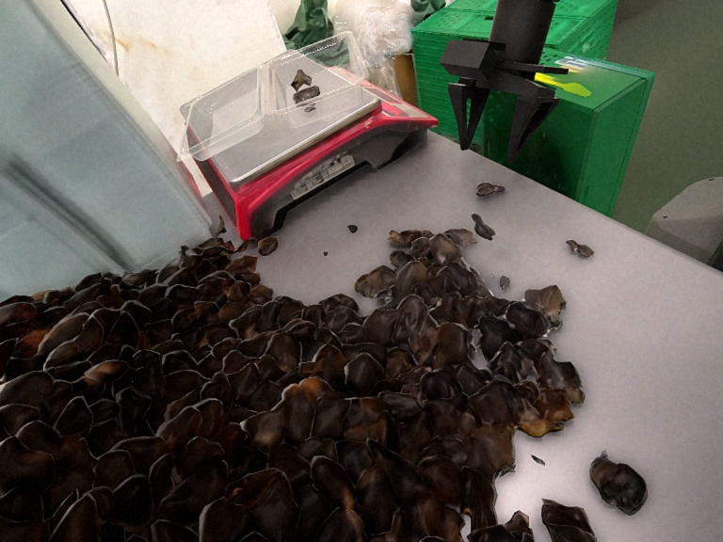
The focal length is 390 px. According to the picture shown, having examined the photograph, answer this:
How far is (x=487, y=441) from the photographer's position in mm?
308

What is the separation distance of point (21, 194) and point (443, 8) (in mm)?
1704

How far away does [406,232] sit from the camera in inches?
18.67

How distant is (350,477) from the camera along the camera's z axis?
1.000 ft

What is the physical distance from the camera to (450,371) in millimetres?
342

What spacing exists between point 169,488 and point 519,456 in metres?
0.277

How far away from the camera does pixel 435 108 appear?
5.696 feet

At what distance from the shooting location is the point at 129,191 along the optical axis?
1.469ft

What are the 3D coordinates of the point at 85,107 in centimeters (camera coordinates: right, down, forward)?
(-26.7, -15.8, 38.1)

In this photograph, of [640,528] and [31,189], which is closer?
[640,528]

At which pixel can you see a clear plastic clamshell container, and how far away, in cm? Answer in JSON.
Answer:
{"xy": [237, 102], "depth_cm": 59.9}

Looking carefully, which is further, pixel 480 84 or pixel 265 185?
pixel 265 185

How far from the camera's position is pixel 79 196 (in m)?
0.426

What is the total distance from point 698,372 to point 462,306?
0.192m

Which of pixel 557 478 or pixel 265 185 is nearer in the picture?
pixel 557 478

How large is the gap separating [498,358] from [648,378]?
118mm

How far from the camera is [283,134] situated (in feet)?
1.706

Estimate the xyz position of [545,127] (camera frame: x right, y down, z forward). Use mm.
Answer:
(630, -491, 1352)

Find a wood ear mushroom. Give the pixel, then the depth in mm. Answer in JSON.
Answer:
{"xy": [554, 397], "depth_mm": 321}
